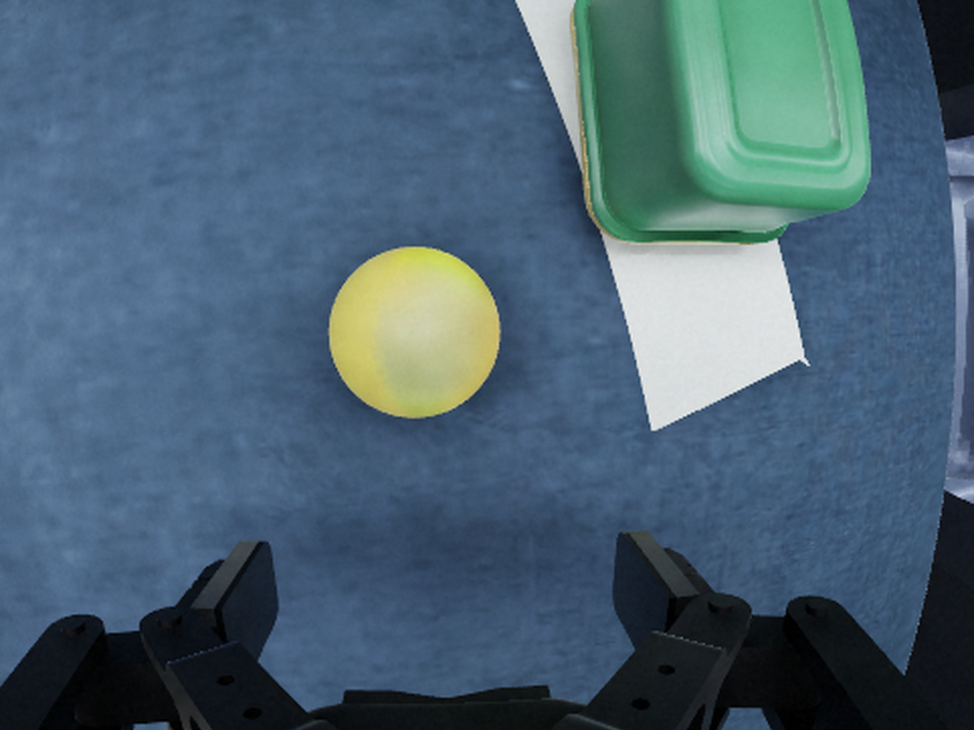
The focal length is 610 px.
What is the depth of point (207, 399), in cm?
20.7
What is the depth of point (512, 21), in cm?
18.4
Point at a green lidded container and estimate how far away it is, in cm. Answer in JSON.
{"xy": [724, 148], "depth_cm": 12.0}
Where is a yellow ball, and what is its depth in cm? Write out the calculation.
Location: (417, 354)
Edges: (414, 246), (414, 418)
Size in pixels = 418 - 246 = 172 px
Real size: about 4.8 cm
Depth = focal length * real size / size in pixels = 610 * 4.8 / 172 = 17.0 cm
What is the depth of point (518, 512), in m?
0.216
